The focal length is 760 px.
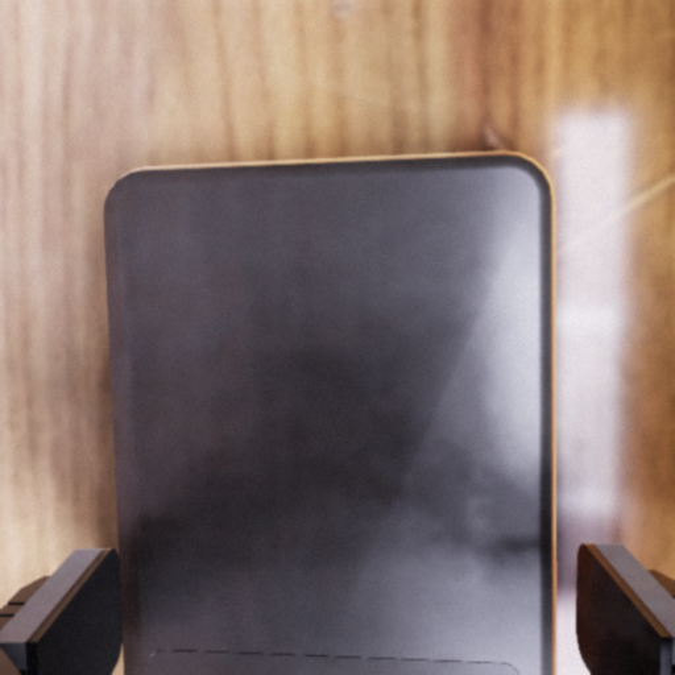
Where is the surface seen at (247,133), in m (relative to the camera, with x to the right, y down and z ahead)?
(-0.018, -0.041, 0.154)

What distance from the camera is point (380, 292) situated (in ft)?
0.45

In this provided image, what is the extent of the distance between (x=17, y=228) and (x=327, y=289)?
0.237 feet

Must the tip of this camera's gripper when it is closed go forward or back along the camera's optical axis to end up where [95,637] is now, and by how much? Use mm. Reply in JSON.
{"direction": "back", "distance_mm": 20}

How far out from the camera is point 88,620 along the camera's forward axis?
125 millimetres

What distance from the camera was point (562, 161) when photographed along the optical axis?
146mm

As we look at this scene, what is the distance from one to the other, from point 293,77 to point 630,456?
101 mm

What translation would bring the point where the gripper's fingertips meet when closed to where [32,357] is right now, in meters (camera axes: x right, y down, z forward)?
(-0.068, -0.043, 0.016)

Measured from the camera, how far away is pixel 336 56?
150 millimetres

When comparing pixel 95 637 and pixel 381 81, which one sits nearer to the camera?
pixel 95 637

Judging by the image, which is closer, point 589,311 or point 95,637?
point 95,637

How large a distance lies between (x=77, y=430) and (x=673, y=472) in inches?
4.84

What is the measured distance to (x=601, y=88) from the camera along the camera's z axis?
14.5 centimetres

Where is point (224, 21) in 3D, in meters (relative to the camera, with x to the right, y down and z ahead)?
(-0.023, -0.064, 0.153)

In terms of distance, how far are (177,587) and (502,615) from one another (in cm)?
6.1

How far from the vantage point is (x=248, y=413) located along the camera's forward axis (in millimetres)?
140

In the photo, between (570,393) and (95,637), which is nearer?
(95,637)

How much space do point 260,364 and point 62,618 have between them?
0.173 feet

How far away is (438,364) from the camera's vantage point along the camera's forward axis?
0.444 ft

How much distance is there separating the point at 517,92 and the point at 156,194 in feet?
0.24

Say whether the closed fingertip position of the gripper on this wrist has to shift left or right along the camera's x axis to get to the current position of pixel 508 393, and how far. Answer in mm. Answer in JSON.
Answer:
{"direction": "right", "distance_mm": 28}

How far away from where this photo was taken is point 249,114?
6.04 inches

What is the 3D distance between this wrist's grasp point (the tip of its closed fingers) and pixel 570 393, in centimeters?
5.7

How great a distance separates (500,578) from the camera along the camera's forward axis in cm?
13.7

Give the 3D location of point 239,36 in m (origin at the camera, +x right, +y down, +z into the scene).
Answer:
(-0.020, -0.061, 0.152)
